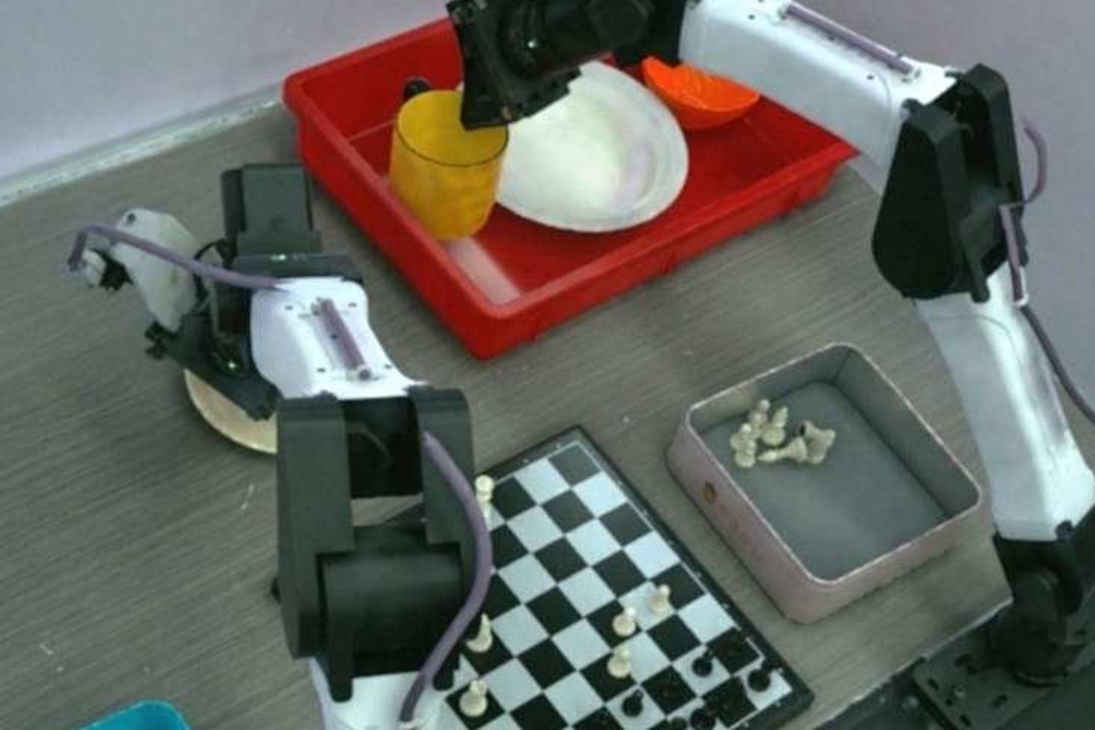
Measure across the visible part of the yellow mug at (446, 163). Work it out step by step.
Actual span ~ 8.6 cm
Opposite edges: (393, 149), (500, 178)
Span in the image = sqrt((500 - 393)**2 + (178 - 149)**2) = 111 px
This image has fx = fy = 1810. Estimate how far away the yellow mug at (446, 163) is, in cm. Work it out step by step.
Distance from the camera = focal length * actual span / span in the image = 1810 * 8.6 / 111 = 140.2 cm
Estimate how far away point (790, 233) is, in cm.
161.7
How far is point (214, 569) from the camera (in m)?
1.291
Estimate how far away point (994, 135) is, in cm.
116.1
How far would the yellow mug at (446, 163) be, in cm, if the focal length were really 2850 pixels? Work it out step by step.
Distance from the camera = focal length * actual span / span in the image = 2850 * 8.6 / 111 = 220.8 cm
